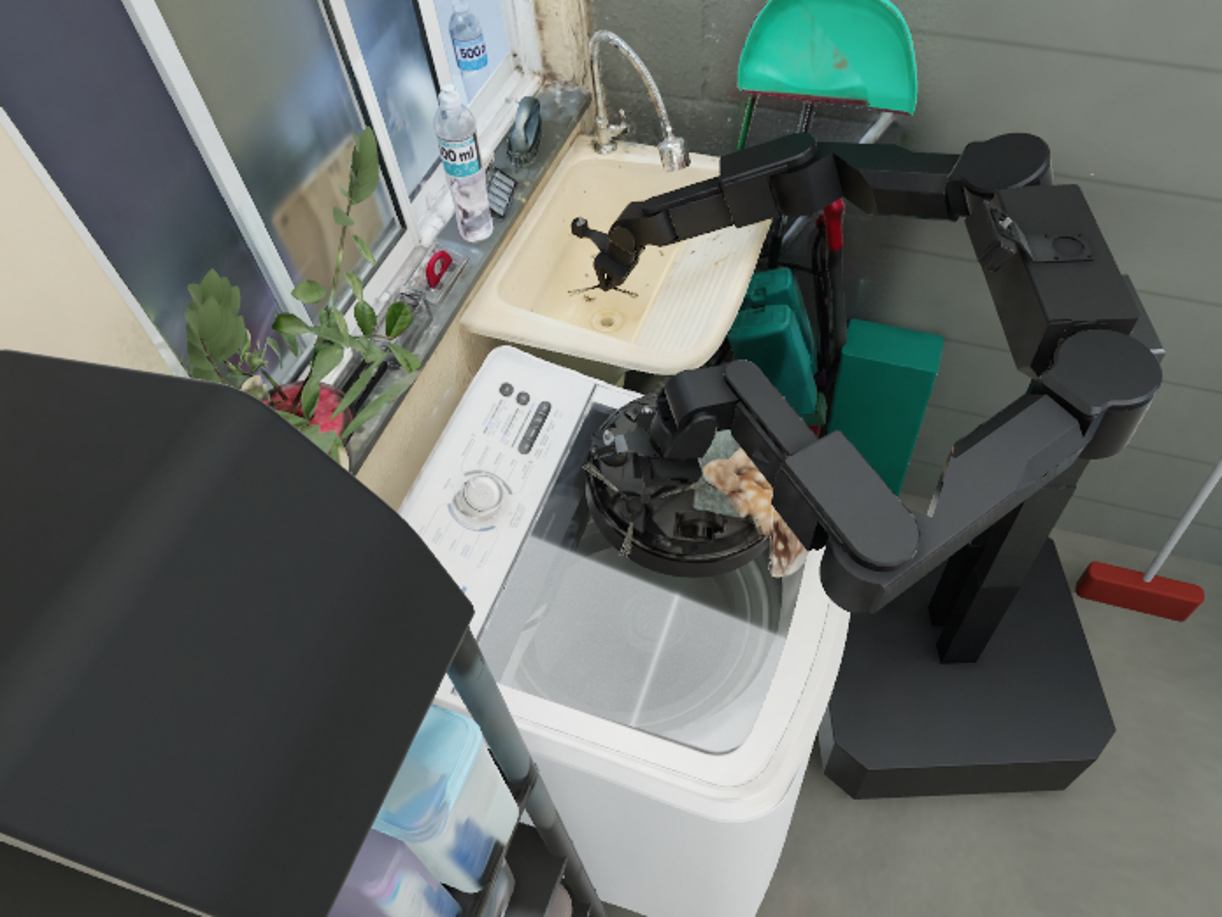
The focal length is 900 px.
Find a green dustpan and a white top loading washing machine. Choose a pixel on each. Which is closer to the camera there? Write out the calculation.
Green dustpan: pixel (805, 62), depth ≈ 154.4 cm
White top loading washing machine: pixel (728, 856), depth ≈ 133.4 cm
Compare the depths: 133.4 < 154.4
Answer: white top loading washing machine
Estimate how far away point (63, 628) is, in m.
0.47
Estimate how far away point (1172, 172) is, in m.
1.63
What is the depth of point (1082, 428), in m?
1.03
